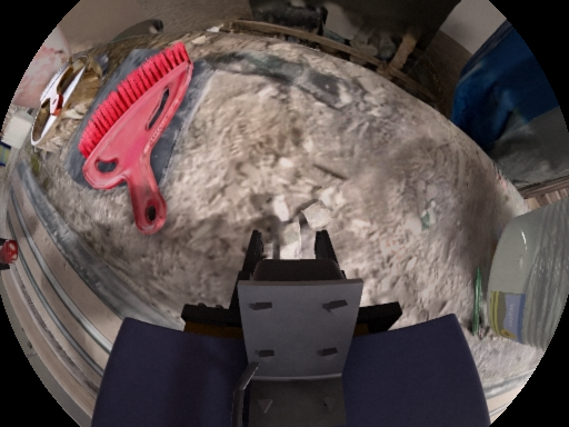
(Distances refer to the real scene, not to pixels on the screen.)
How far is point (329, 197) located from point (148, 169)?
0.16 meters

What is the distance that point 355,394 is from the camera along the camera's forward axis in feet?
0.14

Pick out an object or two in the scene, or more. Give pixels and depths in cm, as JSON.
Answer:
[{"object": "pink plastic hand brush", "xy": [131, 102], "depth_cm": 16.2}]

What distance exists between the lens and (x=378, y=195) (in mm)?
161

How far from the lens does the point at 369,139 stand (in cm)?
16.5

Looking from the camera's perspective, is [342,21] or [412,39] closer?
[412,39]

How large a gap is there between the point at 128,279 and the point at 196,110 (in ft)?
0.59

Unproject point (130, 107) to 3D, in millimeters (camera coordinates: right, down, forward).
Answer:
(-166, -115, 154)

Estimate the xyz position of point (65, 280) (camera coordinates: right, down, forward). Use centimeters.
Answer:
(-26.6, 8.1, 13.2)

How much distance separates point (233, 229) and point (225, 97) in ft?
0.42

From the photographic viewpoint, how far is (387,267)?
0.508ft

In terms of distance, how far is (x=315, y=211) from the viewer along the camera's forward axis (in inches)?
6.05

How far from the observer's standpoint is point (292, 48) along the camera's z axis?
0.574ft

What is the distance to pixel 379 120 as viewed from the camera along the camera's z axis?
0.543 ft

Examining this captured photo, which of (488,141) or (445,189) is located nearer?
(445,189)

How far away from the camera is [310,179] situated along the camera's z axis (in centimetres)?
16.4

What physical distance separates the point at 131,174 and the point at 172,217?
61 millimetres

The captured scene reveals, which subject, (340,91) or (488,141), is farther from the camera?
(488,141)
